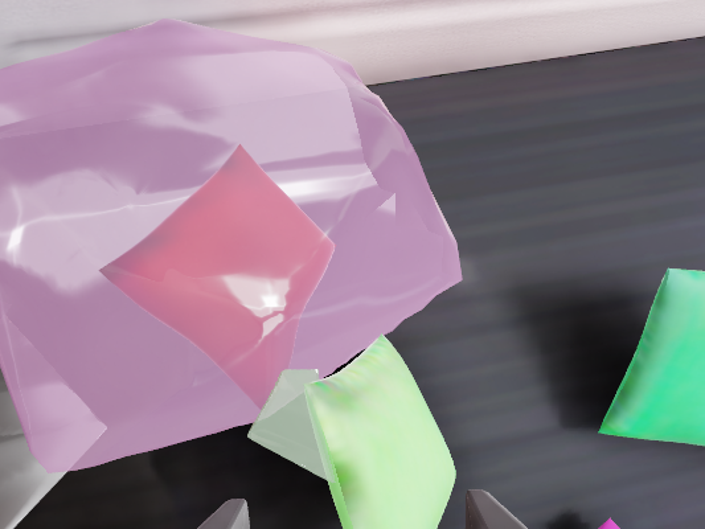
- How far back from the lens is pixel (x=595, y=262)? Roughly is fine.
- 23 centimetres
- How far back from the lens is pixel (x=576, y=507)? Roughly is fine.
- 21 centimetres
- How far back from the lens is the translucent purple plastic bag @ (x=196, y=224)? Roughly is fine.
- 17 centimetres
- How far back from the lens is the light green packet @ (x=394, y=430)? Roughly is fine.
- 17 centimetres
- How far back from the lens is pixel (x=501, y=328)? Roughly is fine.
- 22 centimetres
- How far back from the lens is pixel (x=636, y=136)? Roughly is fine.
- 24 centimetres
